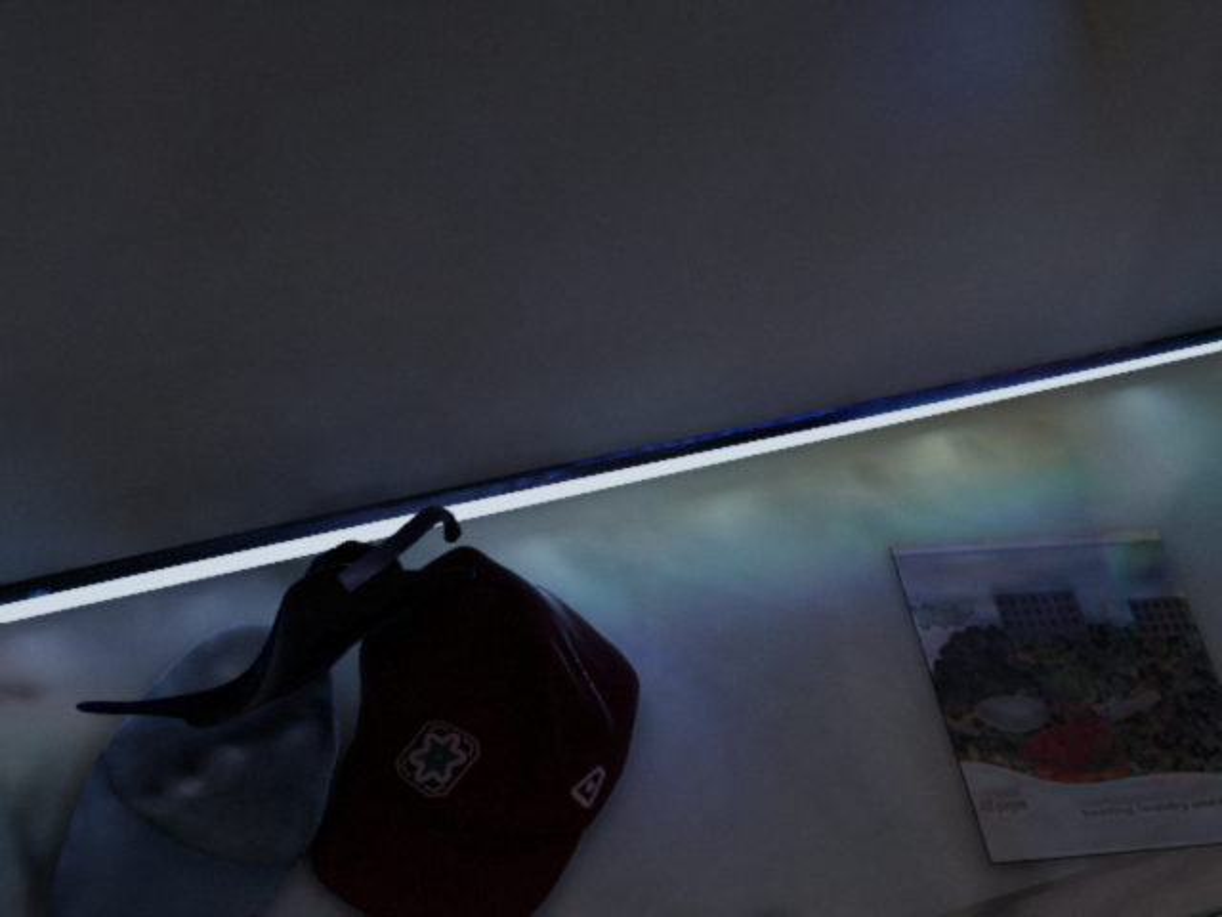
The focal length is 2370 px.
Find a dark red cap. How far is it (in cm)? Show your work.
Location: (482, 728)
Opposite edges: (360, 696), (586, 827)
Apparent size = sqrt((586 - 360)^2 + (827 - 696)^2) = 261 px
Actual size: about 17.3 cm
Depth = focal length * actual size / apparent size = 2370 * 17.3 / 261 = 157.1 cm
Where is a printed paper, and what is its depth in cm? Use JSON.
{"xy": [1060, 673], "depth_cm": 173.4}
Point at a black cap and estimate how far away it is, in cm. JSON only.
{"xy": [300, 650], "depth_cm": 155.7}
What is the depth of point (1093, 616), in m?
1.774
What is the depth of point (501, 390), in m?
1.658
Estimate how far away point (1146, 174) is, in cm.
174.7
